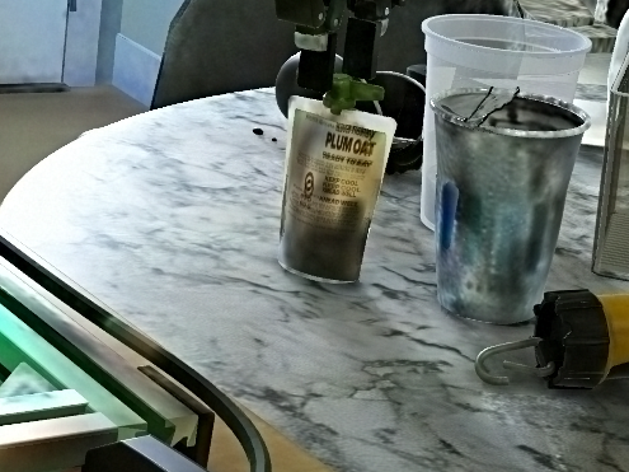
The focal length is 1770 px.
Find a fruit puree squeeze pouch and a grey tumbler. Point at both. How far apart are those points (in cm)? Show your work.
Fruit puree squeeze pouch: pixel (327, 130), depth ≈ 109.5 cm
Grey tumbler: pixel (494, 158), depth ≈ 102.5 cm
Gap across the image ≈ 9.7 cm
Depth gap = 109.5 - 102.5 = 7.0 cm
Straight-line distance = √(gap across the image² + depth gap²) = √(9.7² + 7.0²) = 12.0 cm
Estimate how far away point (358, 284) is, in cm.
110.0
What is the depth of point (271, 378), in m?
0.95
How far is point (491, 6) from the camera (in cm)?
201.2
